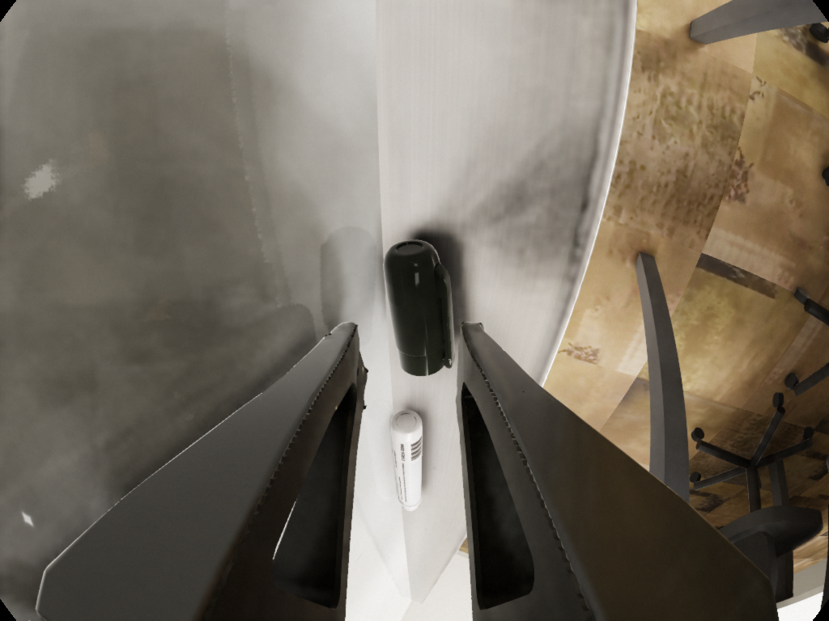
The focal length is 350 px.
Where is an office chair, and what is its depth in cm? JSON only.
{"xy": [794, 382], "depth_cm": 64.6}
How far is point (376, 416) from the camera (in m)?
0.133
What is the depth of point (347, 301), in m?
0.089
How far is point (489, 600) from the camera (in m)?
0.051
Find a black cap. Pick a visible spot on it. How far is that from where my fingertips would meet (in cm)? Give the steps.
Where the fingertips would meet: at (409, 343), depth ≈ 8.3 cm
Black cap: at (419, 337), depth ≈ 9.9 cm
Forward = object depth - fingertip depth = 9.9 - 8.3 = 1.6 cm
Right of the fingertips ≈ 0.3 cm
Down from the fingertips ≈ 0.0 cm
Total distance = sqrt(forward^2 + right^2 + down^2) = sqrt(1.6^2 + 0.3^2 + 0.0^2) = 1.6 cm
